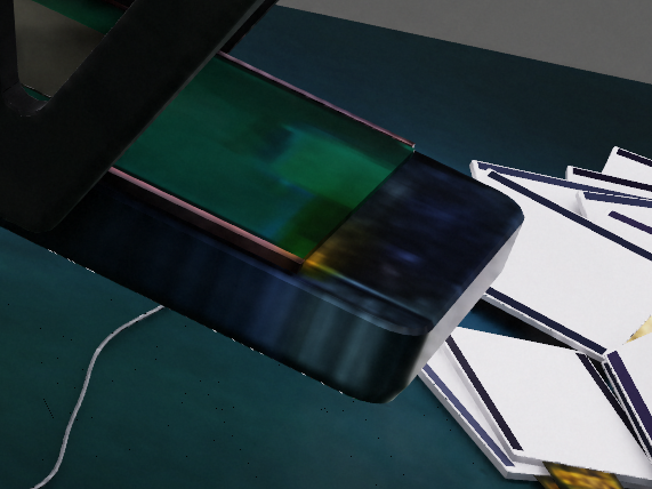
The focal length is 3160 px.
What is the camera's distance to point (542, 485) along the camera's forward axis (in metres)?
0.74

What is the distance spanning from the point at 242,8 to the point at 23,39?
0.195 ft

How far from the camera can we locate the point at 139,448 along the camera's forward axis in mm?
691

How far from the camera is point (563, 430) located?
2.517 ft

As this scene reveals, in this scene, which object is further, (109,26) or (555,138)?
(555,138)

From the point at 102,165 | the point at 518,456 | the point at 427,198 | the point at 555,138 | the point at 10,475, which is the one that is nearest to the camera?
the point at 102,165

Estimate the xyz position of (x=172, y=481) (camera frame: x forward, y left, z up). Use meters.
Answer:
(0.683, 0.033, -0.051)

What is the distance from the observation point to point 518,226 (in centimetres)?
40.5

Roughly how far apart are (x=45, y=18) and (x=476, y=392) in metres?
0.38

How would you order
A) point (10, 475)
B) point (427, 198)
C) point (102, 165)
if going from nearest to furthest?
point (102, 165), point (427, 198), point (10, 475)

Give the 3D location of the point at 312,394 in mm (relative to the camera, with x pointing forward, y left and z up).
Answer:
(747, 3, -36)

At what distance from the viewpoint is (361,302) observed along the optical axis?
36.5cm

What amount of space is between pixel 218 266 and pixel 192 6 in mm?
35

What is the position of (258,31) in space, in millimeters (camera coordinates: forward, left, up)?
(965, 21, 65)

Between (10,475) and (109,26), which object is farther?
(10,475)

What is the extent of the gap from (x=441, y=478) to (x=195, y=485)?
2.83 inches

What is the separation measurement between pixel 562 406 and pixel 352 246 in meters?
0.41

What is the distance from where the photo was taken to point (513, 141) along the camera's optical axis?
95.9 cm

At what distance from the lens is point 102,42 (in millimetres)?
354

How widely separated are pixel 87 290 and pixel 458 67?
276mm

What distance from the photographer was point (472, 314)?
2.709 feet

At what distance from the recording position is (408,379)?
36.8cm

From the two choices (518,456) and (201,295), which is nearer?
(201,295)
